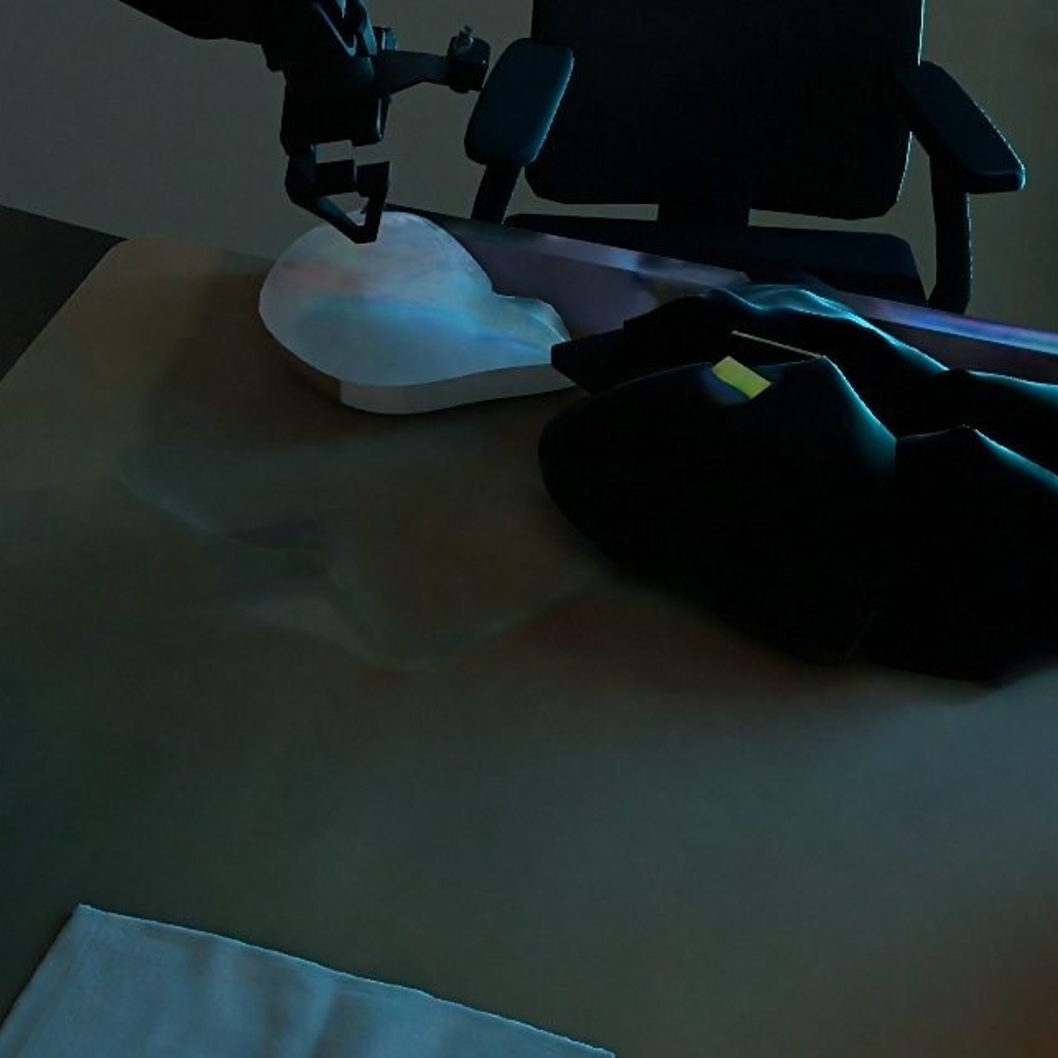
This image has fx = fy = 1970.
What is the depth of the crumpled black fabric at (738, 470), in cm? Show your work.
Actual size: about 21.8 cm
Edges: (595, 395), (898, 554)
Size in pixels = sqrt((898 - 595)^2 + (554 - 395)^2) = 342 px
Depth = focal length * actual size / size in pixels = 1970 * 21.8 / 342 = 125.6 cm
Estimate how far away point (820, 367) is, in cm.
127.3
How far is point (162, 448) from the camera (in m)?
1.379
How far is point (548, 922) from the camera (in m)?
1.056
